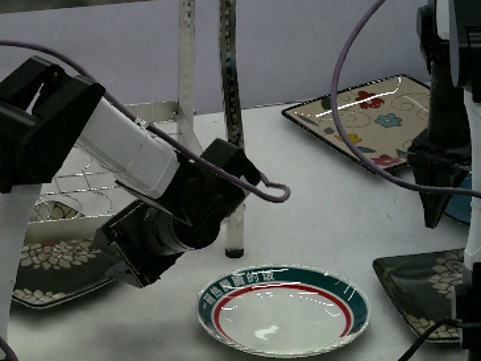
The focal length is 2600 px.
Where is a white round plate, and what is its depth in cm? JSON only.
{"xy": [248, 316], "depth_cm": 303.5}
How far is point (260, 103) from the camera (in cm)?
358.5
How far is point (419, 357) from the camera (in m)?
2.97
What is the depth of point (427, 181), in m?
3.10
